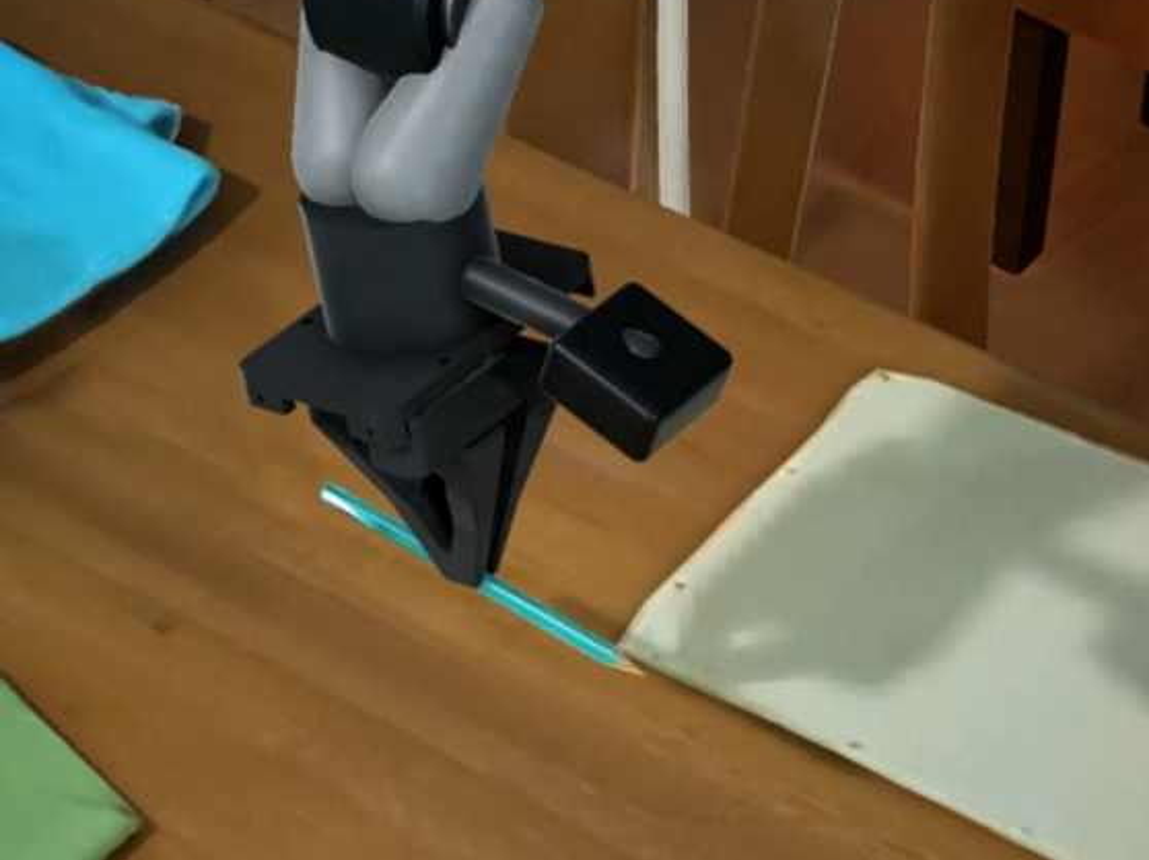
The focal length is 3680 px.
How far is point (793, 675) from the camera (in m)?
1.29
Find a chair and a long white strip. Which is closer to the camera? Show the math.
Chair: at (960, 297), depth ≈ 178.5 cm
Long white strip: at (674, 44), depth ≈ 248.0 cm
Comparison: 178.5 < 248.0
Answer: chair
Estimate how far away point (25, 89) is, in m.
1.50
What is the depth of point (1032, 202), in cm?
265.2
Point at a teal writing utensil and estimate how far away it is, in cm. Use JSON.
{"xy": [511, 599], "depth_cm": 119.1}
